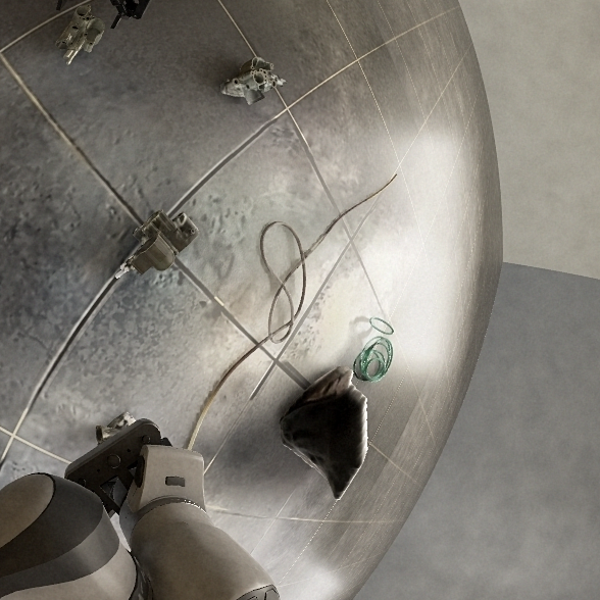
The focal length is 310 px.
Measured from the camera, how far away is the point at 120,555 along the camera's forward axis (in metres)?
0.129

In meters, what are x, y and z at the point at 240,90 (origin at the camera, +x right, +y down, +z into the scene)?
(-0.113, -0.405, 0.501)

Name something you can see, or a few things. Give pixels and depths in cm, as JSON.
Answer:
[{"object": "grey carburetor", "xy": [252, 90], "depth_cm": 49.4}, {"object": "black angular chunk", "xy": [339, 431], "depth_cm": 69.2}]

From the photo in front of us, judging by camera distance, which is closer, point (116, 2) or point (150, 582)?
point (150, 582)

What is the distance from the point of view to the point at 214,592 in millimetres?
127

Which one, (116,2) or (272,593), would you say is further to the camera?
(116,2)

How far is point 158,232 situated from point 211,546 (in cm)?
39.3

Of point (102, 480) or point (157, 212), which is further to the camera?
point (157, 212)

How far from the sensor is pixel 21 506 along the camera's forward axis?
0.095 m

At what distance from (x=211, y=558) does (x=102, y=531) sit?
0.255ft

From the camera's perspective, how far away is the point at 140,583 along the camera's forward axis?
12.7 centimetres

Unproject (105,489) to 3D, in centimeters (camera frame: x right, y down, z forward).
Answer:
(-25.8, 25.1, 30.4)

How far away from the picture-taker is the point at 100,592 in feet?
0.311

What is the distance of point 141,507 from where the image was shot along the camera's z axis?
0.211 meters

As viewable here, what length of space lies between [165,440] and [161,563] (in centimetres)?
24.4

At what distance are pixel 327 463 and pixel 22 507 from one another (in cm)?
69.1

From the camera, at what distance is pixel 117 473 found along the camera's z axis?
0.779 ft

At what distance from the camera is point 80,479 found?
0.209 metres
